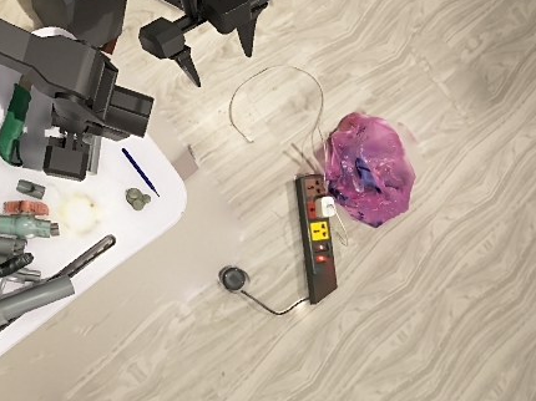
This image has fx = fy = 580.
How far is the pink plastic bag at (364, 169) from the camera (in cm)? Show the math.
Physical size ~ 27.2 cm
Endpoints: (340, 121), (390, 220)
Size in the image = sqrt((390 - 340)**2 + (220 - 121)**2) = 111 px
Depth = focal length * physical size / size in the image = 580 * 27.2 / 111 = 142.1 cm
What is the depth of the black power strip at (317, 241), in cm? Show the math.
Physical size ~ 30.2 cm
Endpoints: (309, 174), (324, 297)
Size in the image = sqrt((324 - 309)**2 + (297 - 174)**2) = 124 px
Depth = focal length * physical size / size in the image = 580 * 30.2 / 124 = 141.3 cm
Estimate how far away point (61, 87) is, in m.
0.680
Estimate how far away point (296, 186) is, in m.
1.441
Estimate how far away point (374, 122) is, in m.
1.390
